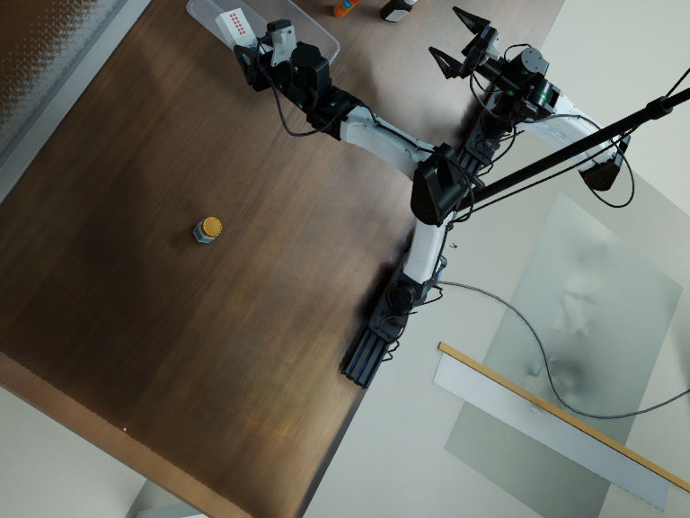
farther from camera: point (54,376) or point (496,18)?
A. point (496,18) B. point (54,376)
A. point (496,18)
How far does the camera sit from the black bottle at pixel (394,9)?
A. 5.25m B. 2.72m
B. 2.72m
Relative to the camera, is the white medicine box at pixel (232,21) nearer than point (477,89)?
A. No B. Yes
B. Yes
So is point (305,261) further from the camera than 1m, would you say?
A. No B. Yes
B. Yes
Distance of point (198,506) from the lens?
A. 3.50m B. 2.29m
B. 2.29m
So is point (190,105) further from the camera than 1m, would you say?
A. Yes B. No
A. Yes
